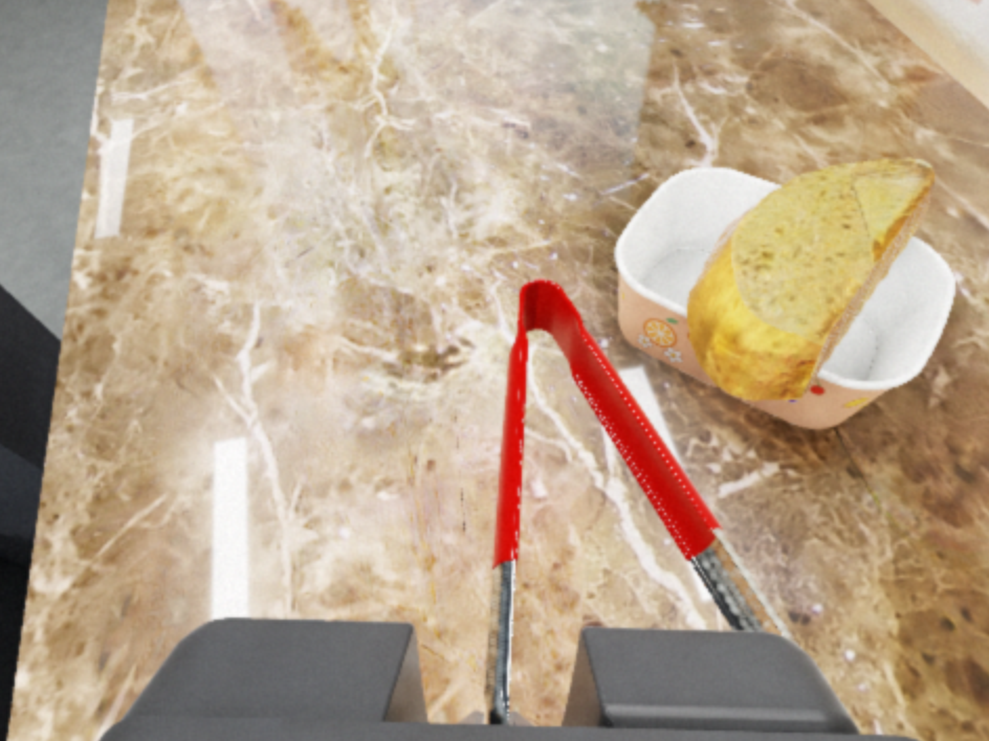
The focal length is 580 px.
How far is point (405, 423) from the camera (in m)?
0.33
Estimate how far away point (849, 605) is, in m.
0.28
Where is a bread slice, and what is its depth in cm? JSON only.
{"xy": [847, 235], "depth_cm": 27.9}
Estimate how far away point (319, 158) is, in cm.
44.7
